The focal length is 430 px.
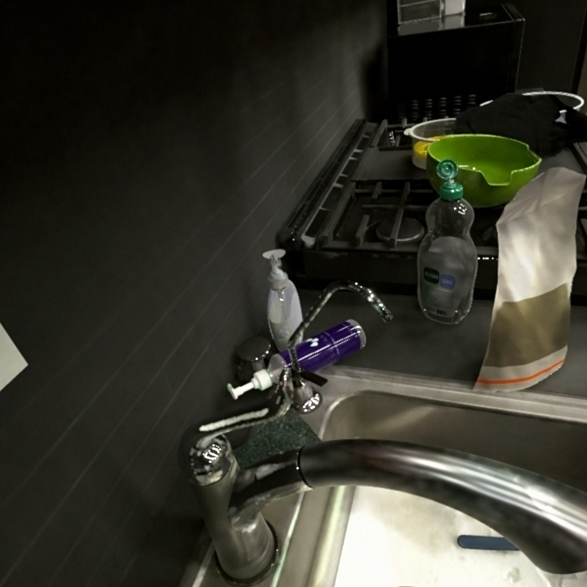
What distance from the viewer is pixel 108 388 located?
411mm

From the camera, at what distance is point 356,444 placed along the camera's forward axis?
30.5 centimetres

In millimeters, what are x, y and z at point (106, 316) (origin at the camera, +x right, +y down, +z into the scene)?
(-175, 21, 403)

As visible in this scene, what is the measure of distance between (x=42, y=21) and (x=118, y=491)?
41.8cm

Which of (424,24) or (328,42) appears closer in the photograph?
(328,42)

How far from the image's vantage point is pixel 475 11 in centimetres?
148.8

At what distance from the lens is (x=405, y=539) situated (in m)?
0.562

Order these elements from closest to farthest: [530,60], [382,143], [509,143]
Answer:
[509,143] < [382,143] < [530,60]

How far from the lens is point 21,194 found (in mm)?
315

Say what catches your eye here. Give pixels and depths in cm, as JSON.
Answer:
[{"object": "faucet spout", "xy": [552, 540], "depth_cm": 25.9}, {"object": "griddle", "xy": [396, 171], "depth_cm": 97.7}, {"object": "grate", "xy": [398, 250], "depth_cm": 72.1}, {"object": "small tap spout", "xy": [338, 285], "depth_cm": 42.5}]

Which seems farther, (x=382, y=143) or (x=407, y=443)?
(x=382, y=143)

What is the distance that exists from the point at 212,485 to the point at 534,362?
1.408ft

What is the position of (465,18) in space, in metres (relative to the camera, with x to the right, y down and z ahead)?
(0.549, -0.878, 1.371)

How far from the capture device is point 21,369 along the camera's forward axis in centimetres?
32.2

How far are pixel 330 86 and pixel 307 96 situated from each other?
0.626ft

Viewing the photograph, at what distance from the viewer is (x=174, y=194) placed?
19.22 inches

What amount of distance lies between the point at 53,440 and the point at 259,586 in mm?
241

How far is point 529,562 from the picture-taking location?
52.0cm
